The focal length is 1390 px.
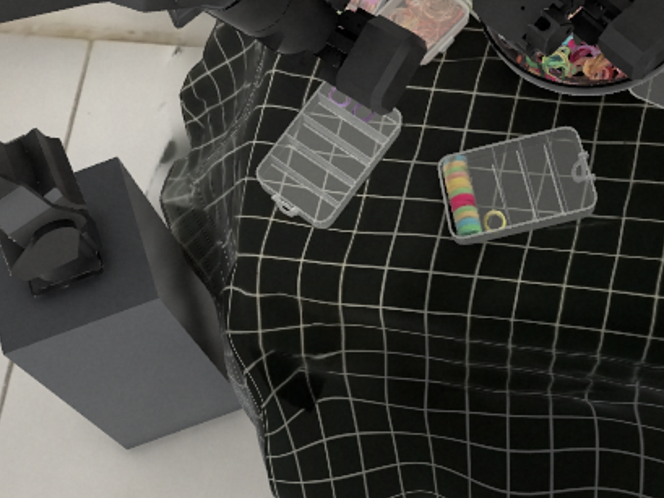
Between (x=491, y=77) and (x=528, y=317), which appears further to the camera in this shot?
(x=491, y=77)

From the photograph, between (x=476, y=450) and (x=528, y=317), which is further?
(x=476, y=450)

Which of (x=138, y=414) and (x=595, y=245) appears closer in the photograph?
(x=595, y=245)

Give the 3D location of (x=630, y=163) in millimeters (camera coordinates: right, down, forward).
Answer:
(244, -70, 1141)

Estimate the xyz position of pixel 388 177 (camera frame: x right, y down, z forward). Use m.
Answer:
(0.047, -0.060, 1.161)

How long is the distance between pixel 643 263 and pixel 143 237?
0.417 metres

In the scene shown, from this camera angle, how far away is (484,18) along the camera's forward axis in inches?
38.94

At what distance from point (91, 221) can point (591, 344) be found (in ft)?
1.385

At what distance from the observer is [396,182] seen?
1159 mm

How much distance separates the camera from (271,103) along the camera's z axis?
1.190 metres

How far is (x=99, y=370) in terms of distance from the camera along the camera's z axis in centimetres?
125.9

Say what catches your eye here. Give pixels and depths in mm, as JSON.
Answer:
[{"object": "clear compartment box", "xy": [499, 172], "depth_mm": 1153}]

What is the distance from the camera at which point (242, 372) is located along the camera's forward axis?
1194 millimetres

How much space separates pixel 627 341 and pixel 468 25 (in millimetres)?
307

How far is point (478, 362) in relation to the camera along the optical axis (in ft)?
3.806

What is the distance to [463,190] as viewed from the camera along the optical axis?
1132mm

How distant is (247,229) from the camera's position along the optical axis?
1.158 metres

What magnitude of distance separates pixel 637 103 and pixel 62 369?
21.52 inches
